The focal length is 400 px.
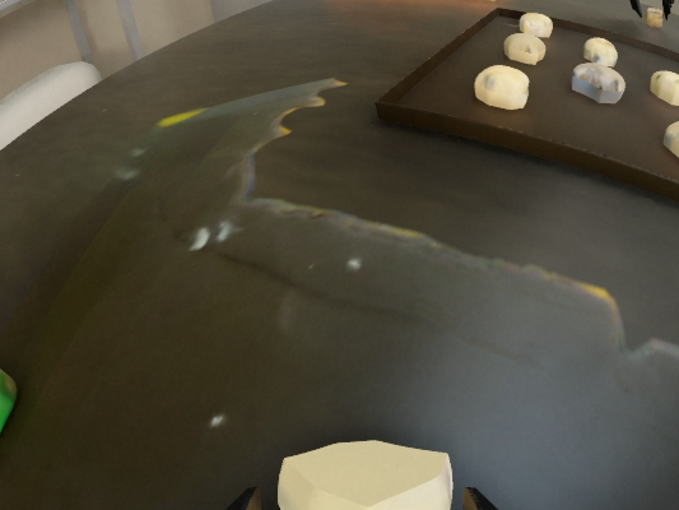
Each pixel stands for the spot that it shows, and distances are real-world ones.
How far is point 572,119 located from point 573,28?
31.5 cm

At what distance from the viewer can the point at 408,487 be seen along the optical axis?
72 millimetres

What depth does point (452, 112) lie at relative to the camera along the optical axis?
0.831 ft

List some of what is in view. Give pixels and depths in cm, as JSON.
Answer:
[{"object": "pale cream chunk", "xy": [367, 495], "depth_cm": 6.9}]

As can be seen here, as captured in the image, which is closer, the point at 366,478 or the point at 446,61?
the point at 366,478

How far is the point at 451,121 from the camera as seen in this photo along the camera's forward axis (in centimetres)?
22.7

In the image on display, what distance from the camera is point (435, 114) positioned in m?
0.230

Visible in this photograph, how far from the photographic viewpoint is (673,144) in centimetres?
20.1

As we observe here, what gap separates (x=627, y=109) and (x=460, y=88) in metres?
0.143

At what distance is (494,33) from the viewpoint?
39.6 centimetres

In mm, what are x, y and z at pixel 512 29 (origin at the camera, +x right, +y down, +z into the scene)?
(212, -280, 410)

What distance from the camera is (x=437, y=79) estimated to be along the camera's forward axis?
0.297m

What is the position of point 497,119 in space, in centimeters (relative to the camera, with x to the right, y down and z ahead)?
(10.5, -9.1, 24.3)

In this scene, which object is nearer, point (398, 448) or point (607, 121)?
point (398, 448)

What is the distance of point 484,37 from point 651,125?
0.737 ft

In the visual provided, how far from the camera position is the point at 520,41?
312mm

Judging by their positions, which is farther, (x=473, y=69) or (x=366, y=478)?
(x=473, y=69)

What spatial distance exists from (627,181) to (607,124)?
7.6cm
